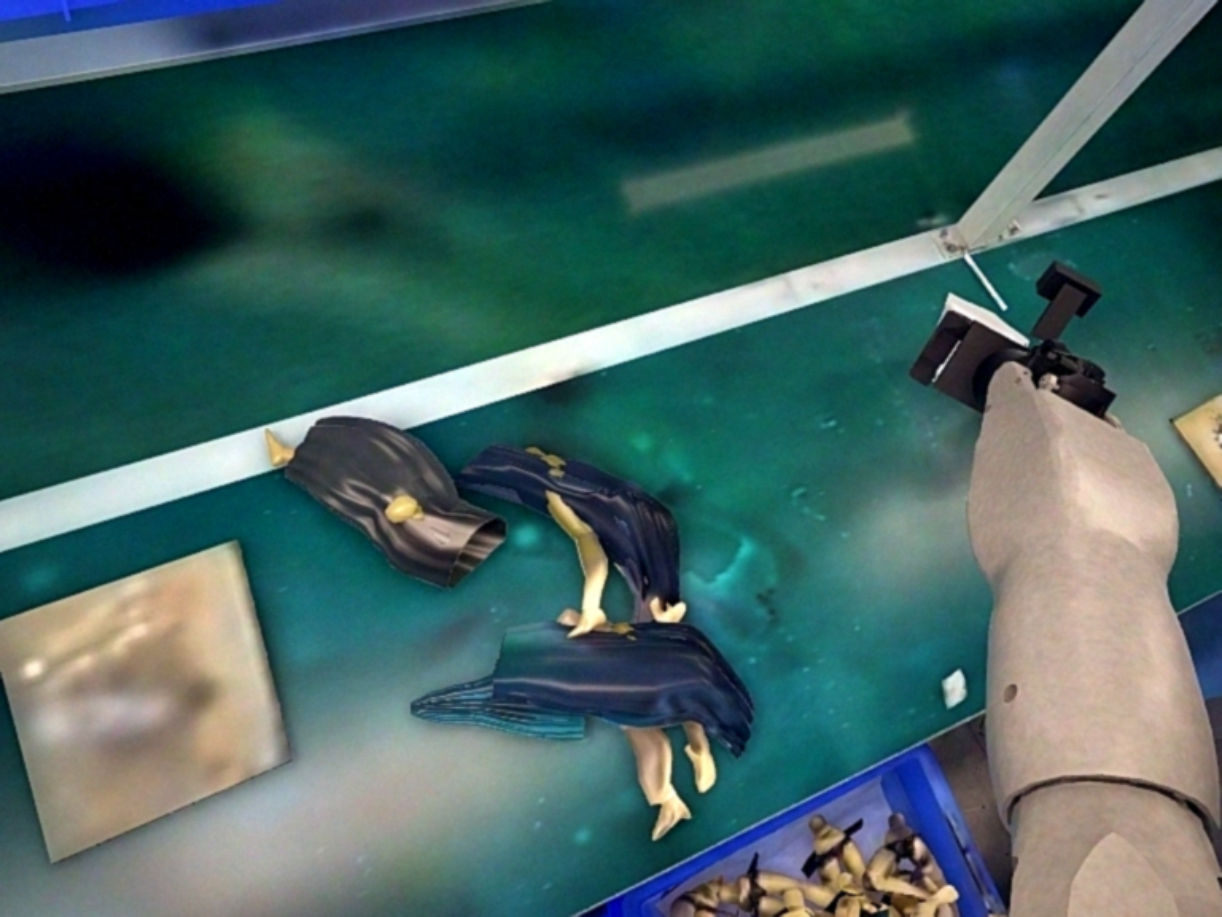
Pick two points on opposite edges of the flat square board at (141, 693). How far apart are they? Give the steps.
Actual size ≈ 17.2 cm
Endpoints: (104, 584), (181, 808)
Size in the image = √((181 − 104)² + (808 − 584)²) = 237 px
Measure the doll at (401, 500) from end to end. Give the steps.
Actual size ≈ 17.1 cm
Endpoints: (313, 426), (478, 564)
Size in the image = √((478 − 313)² + (564 − 426)²) = 215 px
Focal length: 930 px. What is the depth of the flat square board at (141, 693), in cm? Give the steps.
Distance from the camera = focal length × actual size ÷ size in the image = 930 × 17.2 ÷ 237 = 67.5 cm
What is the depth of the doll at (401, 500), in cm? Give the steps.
Distance from the camera = focal length × actual size ÷ size in the image = 930 × 17.1 ÷ 215 = 74.0 cm
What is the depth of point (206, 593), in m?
0.692
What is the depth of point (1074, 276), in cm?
75.6
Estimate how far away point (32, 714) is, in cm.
64.1
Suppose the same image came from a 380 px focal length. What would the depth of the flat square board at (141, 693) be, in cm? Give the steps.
Distance from the camera = focal length × actual size ÷ size in the image = 380 × 17.2 ÷ 237 = 27.6 cm
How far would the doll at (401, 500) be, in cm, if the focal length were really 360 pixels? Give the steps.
Distance from the camera = focal length × actual size ÷ size in the image = 360 × 17.1 ÷ 215 = 28.6 cm
